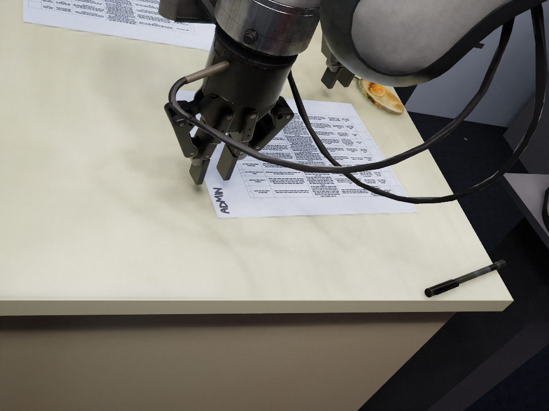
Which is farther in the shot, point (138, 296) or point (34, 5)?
point (34, 5)

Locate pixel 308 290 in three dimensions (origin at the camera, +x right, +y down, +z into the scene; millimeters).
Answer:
(35, 88, 617)

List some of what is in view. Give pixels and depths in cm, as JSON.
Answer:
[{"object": "black pen", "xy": [492, 267], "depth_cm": 73.8}]

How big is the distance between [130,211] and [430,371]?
0.744m

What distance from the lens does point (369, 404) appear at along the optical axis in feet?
4.232

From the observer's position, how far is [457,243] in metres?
0.760

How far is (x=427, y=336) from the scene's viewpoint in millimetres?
802

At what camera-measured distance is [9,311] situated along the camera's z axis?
1.662ft

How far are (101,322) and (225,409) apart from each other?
0.308 meters

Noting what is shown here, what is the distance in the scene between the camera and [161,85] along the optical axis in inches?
30.09

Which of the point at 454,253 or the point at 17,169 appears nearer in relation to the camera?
the point at 17,169

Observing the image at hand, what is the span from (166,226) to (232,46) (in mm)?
200

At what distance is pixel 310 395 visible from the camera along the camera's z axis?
2.840 ft

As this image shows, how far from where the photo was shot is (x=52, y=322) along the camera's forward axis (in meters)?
0.579

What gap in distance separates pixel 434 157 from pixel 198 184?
1828 mm

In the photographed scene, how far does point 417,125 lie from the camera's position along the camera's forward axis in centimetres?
244.0

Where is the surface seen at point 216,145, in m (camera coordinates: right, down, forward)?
(-0.058, -0.060, 0.597)

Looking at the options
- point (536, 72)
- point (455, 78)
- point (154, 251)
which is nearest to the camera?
point (536, 72)
